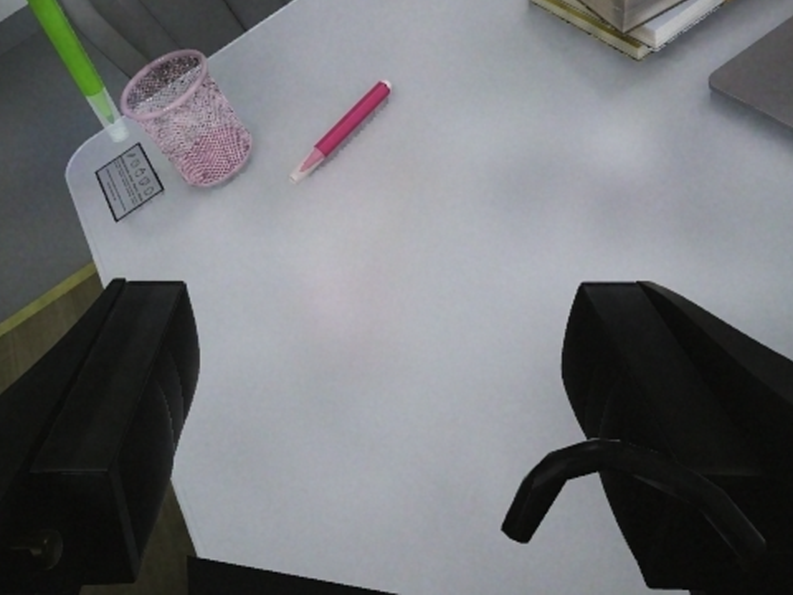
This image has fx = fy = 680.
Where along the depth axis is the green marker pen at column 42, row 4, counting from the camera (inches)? I'd estimate 15.6 inches.
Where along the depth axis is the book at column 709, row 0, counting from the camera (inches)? I'd estimate 20.2 inches.
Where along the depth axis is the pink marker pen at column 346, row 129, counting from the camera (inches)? I'd estimate 23.8 inches.
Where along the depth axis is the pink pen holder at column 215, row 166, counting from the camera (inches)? I'd estimate 25.7 inches.
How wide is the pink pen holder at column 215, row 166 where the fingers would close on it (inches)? Just about 3.0 inches.
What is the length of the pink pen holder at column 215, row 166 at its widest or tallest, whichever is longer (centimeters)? around 12.4 centimeters
